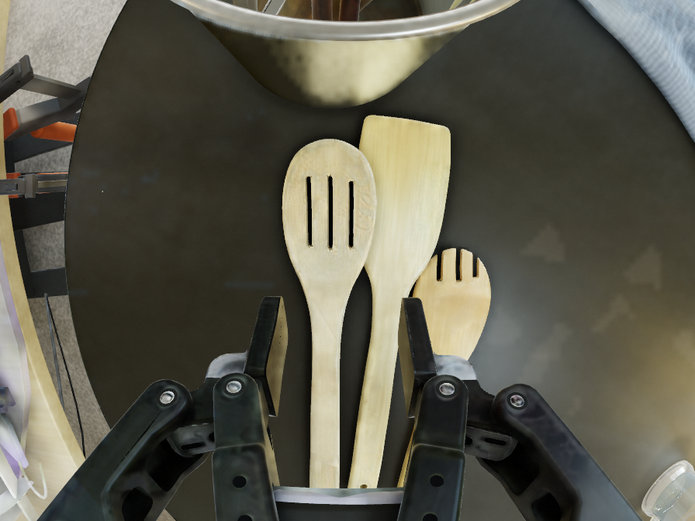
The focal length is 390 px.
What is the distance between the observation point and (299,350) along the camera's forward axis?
0.266m

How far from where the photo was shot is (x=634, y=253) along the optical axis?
0.269 metres

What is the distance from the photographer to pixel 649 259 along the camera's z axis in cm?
27.2

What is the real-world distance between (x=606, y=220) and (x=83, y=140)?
1.309 feet

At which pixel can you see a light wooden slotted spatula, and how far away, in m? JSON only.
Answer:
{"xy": [328, 158], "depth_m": 0.232}

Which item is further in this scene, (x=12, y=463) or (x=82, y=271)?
(x=12, y=463)

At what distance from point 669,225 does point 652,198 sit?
0.035m

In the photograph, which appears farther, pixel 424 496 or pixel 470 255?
pixel 470 255

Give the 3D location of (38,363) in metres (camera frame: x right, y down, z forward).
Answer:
(-0.304, 0.103, 0.290)

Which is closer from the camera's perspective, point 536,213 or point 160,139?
point 160,139

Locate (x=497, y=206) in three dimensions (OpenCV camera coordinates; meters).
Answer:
(0.103, -0.037, 0.253)

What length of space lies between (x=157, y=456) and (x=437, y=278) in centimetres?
20.9

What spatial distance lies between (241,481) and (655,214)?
359 millimetres

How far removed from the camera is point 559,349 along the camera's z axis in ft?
0.924

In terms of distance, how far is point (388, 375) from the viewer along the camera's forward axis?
0.873 ft

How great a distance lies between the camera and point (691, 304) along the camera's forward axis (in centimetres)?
28.7

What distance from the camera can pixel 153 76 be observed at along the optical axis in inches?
8.65

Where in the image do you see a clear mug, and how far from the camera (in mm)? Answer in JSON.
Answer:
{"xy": [675, 498], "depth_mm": 301}

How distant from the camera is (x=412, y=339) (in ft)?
0.374
